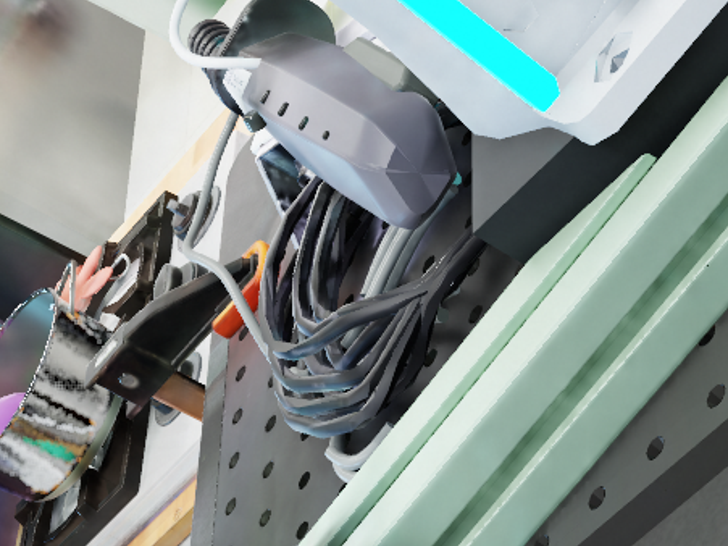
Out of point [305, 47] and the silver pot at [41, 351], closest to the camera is point [305, 47].
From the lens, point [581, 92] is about 25 inches away.
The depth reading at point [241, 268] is 38 inches.
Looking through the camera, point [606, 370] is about 26 inches away.
